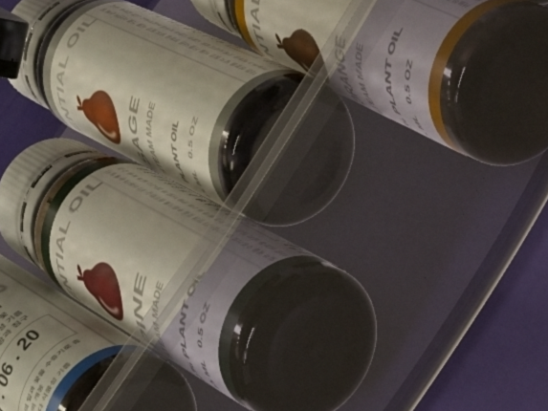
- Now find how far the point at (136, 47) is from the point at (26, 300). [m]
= 0.045
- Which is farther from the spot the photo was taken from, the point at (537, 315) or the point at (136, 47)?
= point at (136, 47)
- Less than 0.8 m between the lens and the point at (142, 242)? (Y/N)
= Y
